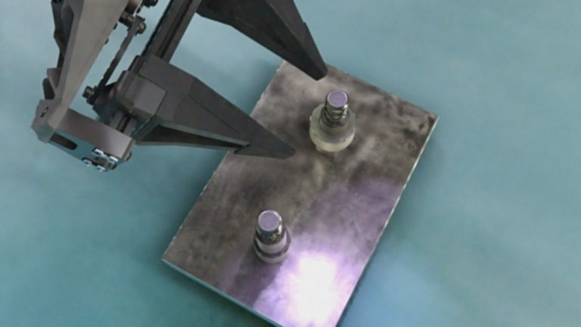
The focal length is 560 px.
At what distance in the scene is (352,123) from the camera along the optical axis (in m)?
0.302

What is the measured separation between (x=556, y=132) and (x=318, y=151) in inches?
6.12

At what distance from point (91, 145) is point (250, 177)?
10.7cm

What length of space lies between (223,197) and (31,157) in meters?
0.132

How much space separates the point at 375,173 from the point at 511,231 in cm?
9.1

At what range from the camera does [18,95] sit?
1.205 ft

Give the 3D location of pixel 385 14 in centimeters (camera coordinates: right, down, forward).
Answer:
(6.5, -10.3, 38.7)

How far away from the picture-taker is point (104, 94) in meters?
0.249

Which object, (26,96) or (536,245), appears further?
(26,96)

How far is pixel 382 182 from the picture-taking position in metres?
0.318

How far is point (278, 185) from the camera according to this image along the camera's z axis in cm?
31.8

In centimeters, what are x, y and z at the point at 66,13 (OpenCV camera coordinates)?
(-9.4, -6.3, 23.7)

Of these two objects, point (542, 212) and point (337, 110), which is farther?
point (542, 212)

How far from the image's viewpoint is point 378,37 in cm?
38.0

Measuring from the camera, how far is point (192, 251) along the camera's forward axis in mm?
306

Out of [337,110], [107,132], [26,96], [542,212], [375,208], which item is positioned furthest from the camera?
[26,96]

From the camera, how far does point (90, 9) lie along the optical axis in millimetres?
227
